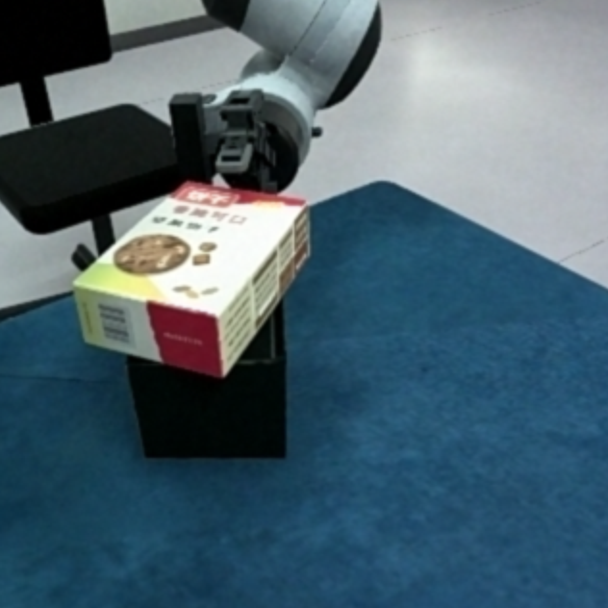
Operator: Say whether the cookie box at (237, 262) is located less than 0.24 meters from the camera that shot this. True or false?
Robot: False.
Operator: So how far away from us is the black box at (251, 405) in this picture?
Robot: About 0.5 meters.
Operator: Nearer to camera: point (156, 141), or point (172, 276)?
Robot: Point (172, 276).
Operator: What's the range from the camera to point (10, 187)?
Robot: About 1.4 meters.
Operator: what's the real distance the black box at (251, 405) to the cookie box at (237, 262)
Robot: About 0.1 meters.
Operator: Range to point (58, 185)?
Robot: About 1.4 meters.
